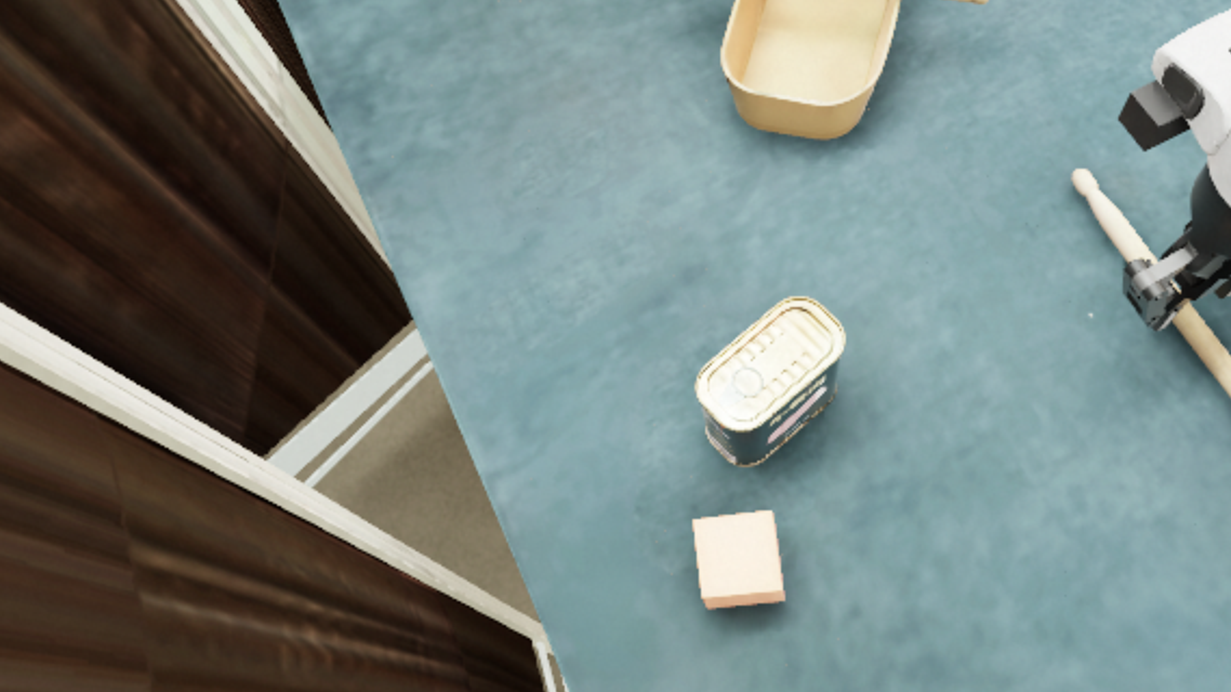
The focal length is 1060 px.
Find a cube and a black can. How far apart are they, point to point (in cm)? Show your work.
Cube: at (723, 567), depth ≈ 66.3 cm
Black can: at (771, 392), depth ≈ 65.8 cm
Difference across the image ≈ 11.3 cm
Depth difference = 66.3 - 65.8 = 0.5 cm
Straight-line distance = √(difference across the image² + depth difference²) = √(11.3² + 0.5²) = 11.3 cm
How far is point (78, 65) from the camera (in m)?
0.793
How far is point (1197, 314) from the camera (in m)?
0.703
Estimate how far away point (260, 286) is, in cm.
111.5
